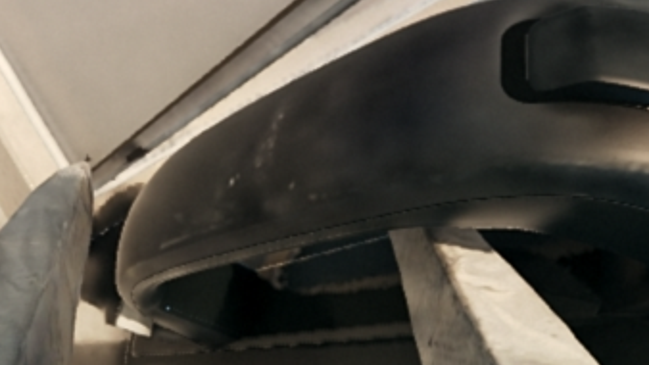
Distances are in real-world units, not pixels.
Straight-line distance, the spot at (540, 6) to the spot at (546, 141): 20 millimeters.
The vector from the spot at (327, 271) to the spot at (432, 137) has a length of 90 millimeters.
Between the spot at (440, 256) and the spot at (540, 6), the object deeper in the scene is the spot at (440, 256).
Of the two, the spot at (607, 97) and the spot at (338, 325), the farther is the spot at (338, 325).
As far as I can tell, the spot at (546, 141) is 71 millimeters from the camera.
